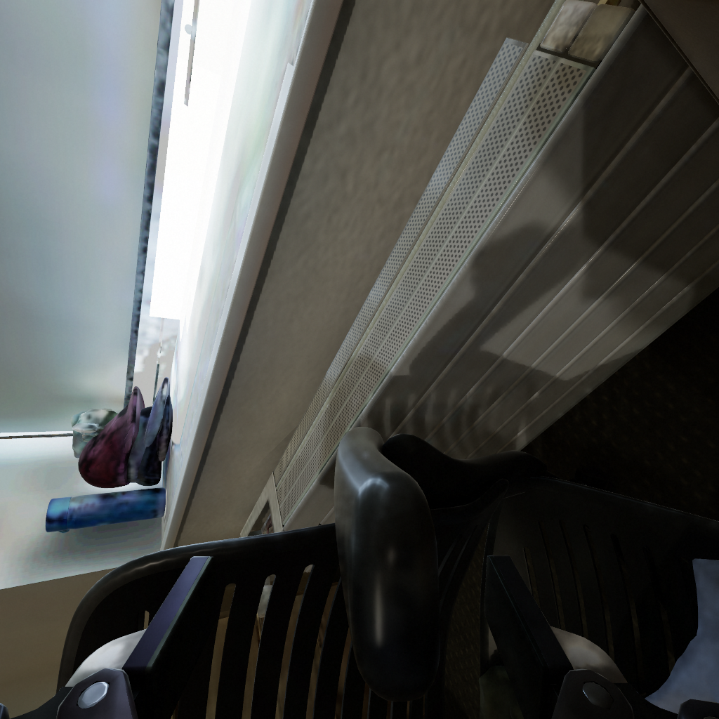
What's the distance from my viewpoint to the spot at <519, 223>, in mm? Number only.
320
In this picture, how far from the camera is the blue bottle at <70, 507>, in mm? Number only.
796
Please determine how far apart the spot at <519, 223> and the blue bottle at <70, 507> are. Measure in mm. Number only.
999
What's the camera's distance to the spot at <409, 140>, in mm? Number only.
372
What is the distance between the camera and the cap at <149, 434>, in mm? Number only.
822
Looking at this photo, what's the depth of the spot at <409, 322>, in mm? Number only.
407
